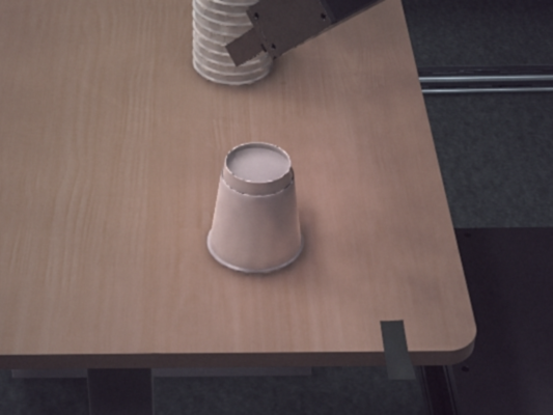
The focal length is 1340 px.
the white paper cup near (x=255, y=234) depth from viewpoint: 1.18 meters
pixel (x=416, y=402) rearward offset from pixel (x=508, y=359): 0.52 meters
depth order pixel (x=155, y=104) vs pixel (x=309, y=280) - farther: Pixel (x=155, y=104)
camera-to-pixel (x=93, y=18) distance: 1.53 meters
